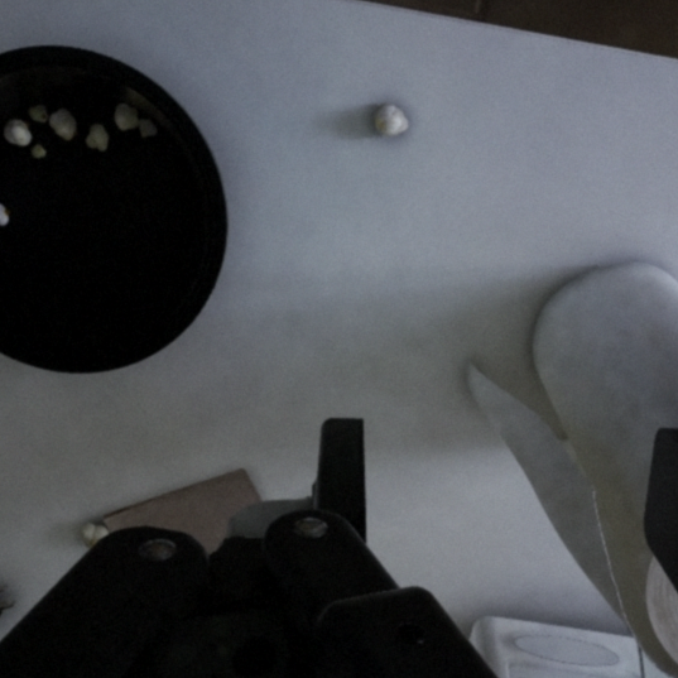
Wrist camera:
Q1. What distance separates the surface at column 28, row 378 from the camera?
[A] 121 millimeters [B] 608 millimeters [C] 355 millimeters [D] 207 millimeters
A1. [B] 608 millimeters

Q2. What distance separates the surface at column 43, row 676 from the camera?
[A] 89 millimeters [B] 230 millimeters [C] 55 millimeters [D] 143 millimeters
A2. [A] 89 millimeters

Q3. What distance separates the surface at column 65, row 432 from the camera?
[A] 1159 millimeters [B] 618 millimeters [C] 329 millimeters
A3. [B] 618 millimeters

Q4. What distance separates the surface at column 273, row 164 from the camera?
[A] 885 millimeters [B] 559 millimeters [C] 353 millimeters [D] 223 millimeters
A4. [B] 559 millimeters

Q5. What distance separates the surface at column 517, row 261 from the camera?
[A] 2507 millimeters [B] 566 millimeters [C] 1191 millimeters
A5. [B] 566 millimeters

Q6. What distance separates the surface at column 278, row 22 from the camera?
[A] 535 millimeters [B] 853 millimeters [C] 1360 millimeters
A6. [A] 535 millimeters

